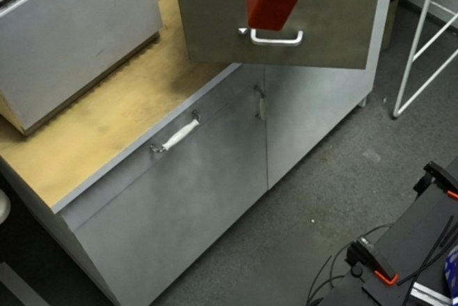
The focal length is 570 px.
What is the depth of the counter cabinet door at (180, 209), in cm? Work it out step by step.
Real span ≈ 60.5 cm
Edges: (100, 275), (265, 140)
Span in the image = √((265 - 100)² + (275 - 140)²) = 213 px
Distance = focal length · real span / span in the image = 570 · 60.5 / 213 = 161.9 cm
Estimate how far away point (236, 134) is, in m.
1.568
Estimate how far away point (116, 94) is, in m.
1.251
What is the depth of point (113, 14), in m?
1.165
